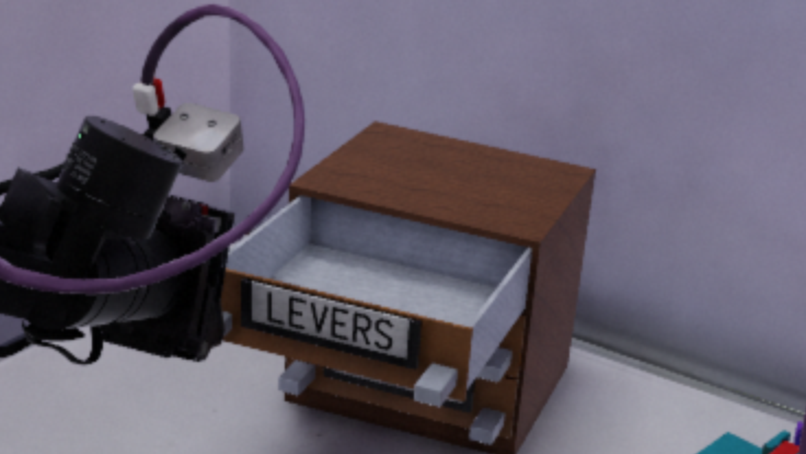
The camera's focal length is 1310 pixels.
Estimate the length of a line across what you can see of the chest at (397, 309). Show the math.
Actual size ≈ 26.8 cm
Opposite edges: (373, 423), (436, 134)
Size in pixels = sqrt((436 - 373)^2 + (423 - 134)^2) = 296 px
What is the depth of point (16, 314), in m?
0.694
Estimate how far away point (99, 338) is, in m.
0.790
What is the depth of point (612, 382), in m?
1.272
